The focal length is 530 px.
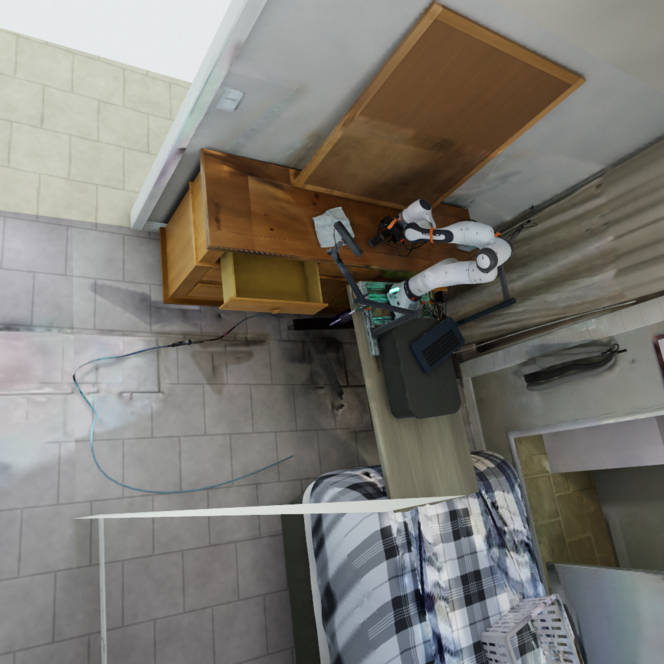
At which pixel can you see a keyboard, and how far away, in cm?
[441,335], 279.0 cm

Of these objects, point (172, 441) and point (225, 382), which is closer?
point (172, 441)

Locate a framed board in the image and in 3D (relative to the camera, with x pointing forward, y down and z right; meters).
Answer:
(412, 152), at (2.568, -0.877, 0.393)

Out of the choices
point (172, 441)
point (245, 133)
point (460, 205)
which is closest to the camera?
point (245, 133)

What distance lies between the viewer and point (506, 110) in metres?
2.405

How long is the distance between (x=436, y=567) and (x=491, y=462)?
807mm

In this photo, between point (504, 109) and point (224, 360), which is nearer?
point (504, 109)

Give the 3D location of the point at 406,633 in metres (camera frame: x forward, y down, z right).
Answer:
(2.411, 1.381, 0.340)

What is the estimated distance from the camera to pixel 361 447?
11.402 feet

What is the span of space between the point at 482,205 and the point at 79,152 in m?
2.464

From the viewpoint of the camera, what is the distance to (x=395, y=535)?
2.535 meters

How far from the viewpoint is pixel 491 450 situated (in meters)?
3.922

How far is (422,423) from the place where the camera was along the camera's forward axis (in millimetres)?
2829

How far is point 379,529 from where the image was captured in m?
2.511

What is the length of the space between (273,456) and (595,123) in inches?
98.84

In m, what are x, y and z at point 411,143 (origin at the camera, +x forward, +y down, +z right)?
(2.506, -0.896, 0.378)

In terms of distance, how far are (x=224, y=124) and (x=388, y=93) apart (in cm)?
72.3

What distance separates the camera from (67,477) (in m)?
2.530

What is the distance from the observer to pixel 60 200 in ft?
9.497
